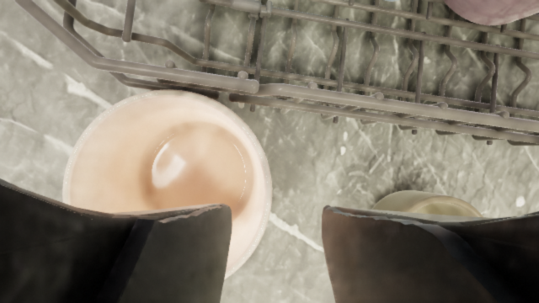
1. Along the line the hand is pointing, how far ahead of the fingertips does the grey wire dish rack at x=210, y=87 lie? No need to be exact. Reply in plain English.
The remaining forward travel before the fingers are even with the grey wire dish rack is 2 in.
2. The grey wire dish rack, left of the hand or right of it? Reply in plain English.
From the hand's current position, the grey wire dish rack is to the left.
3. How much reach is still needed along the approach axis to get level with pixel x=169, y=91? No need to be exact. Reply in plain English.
The approach depth from the fingertips to pixel x=169, y=91 is about 2 in.
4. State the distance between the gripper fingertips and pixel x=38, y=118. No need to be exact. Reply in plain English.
The gap from the gripper tips to pixel x=38, y=118 is around 8 in.
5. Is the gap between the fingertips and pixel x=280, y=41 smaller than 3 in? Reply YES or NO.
NO
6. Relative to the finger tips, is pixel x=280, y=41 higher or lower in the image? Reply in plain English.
In the image, pixel x=280, y=41 appears higher than the finger tips.
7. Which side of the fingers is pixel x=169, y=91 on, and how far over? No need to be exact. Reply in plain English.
Compared with the fingertips, pixel x=169, y=91 sits off to the side by 2 in left.
